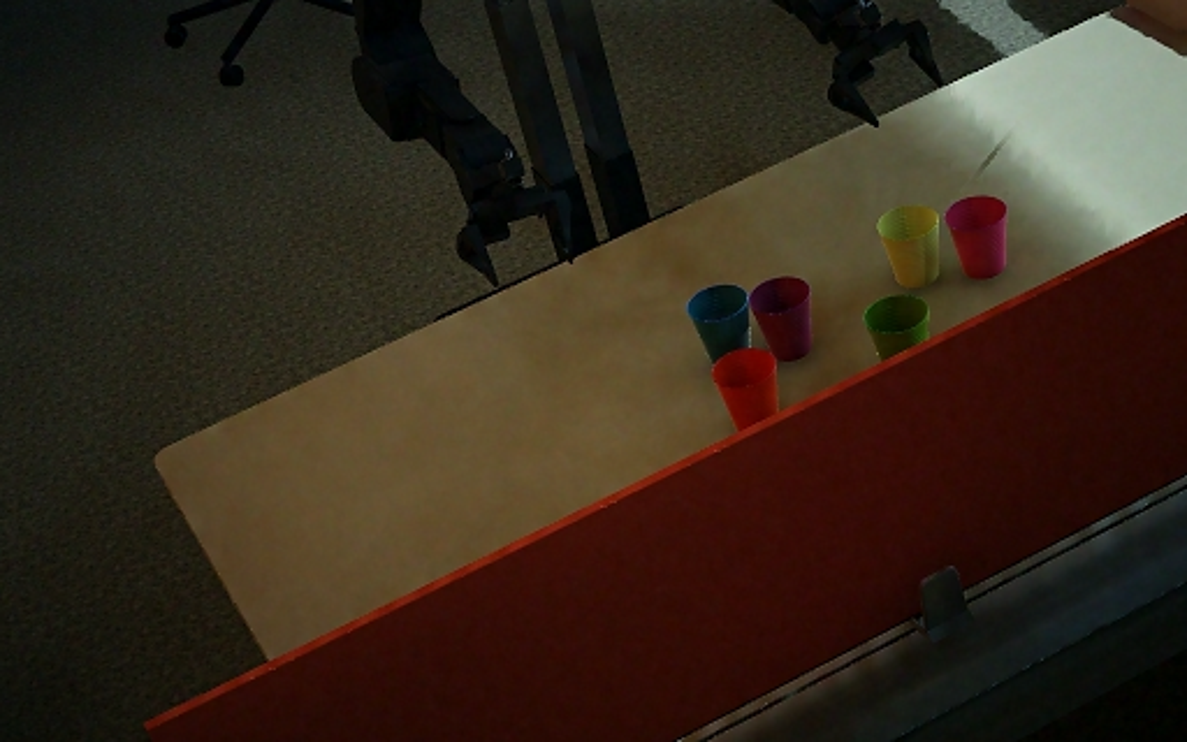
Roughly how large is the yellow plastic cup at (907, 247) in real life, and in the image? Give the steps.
True size ≈ 10.1 cm
Edge pixels: (907, 206), (907, 286)
Apparent size = 286 − 206 = 80 px
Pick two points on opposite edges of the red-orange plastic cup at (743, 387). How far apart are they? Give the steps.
True size ≈ 7.0 cm
Edge pixels: (721, 397), (776, 373)
Apparent size = √((776 − 721)² + (397 − 373)²) = 60 px
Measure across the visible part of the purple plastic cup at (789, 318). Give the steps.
True size ≈ 6.7 cm
Edge pixels: (755, 318), (810, 318)
Apparent size = 810 − 755 = 55 px
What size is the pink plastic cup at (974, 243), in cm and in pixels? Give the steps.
True size ≈ 10.0 cm
Edge pixels: (974, 197), (974, 277)
Apparent size = 277 − 197 = 80 px
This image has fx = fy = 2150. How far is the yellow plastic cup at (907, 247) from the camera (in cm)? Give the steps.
Depth = focal length × true size / apparent size = 2150 × 10.1 / 80 = 271.4 cm
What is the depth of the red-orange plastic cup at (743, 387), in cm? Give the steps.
Depth = focal length × true size / apparent size = 2150 × 7.0 / 60 = 250.8 cm
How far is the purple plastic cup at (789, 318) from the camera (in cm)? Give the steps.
Depth = focal length × true size / apparent size = 2150 × 6.7 / 55 = 261.9 cm
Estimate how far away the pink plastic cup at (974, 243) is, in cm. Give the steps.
Depth = focal length × true size / apparent size = 2150 × 10.0 / 80 = 268.8 cm
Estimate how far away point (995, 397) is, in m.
2.020
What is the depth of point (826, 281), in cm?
273.7
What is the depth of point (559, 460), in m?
2.573
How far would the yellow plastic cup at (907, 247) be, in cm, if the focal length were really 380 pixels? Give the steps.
Depth = focal length × true size / apparent size = 380 × 10.1 / 80 = 48.0 cm
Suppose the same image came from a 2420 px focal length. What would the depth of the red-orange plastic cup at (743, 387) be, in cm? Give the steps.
Depth = focal length × true size / apparent size = 2420 × 7.0 / 60 = 282.3 cm
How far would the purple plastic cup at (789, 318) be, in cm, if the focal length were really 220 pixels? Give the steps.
Depth = focal length × true size / apparent size = 220 × 6.7 / 55 = 26.8 cm
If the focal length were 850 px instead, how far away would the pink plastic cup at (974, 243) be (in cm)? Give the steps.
Depth = focal length × true size / apparent size = 850 × 10.0 / 80 = 106.2 cm
